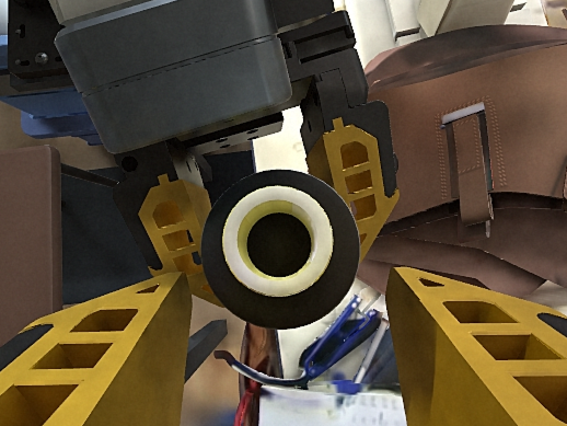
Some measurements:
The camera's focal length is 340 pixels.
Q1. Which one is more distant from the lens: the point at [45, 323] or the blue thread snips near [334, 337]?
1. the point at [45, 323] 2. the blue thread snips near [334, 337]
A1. 2. the blue thread snips near [334, 337]

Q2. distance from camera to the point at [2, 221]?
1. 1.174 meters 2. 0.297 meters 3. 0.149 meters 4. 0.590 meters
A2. 4. 0.590 meters

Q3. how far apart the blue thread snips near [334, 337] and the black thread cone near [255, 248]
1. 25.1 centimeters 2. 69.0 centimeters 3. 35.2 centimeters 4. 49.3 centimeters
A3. 1. 25.1 centimeters

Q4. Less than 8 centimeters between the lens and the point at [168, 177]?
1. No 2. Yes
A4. 1. No

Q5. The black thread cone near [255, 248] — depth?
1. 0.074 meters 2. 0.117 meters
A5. 1. 0.074 meters

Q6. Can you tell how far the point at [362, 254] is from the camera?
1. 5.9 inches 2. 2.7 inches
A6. 1. 5.9 inches

